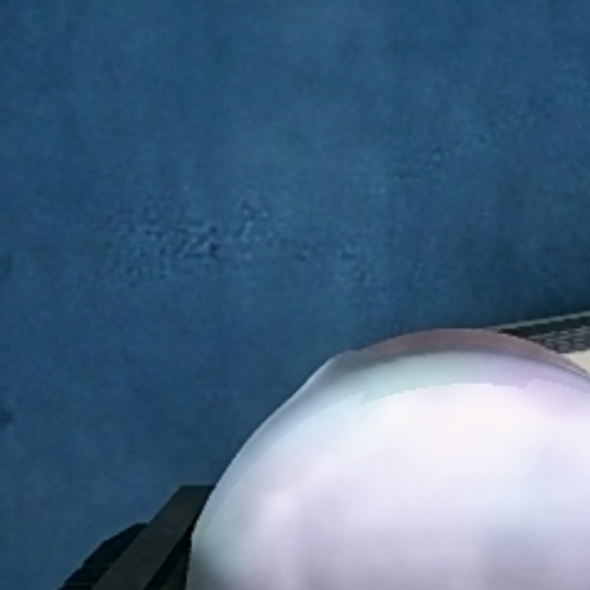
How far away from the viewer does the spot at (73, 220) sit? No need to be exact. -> The distance between the lens and the spot at (73, 220) is 22 cm.
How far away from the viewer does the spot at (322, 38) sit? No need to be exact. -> The distance between the lens and the spot at (322, 38) is 20 cm.
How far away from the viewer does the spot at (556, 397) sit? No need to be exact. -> The distance between the lens and the spot at (556, 397) is 7 cm.
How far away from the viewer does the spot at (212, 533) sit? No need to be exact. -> The distance between the lens and the spot at (212, 533) is 8 cm.
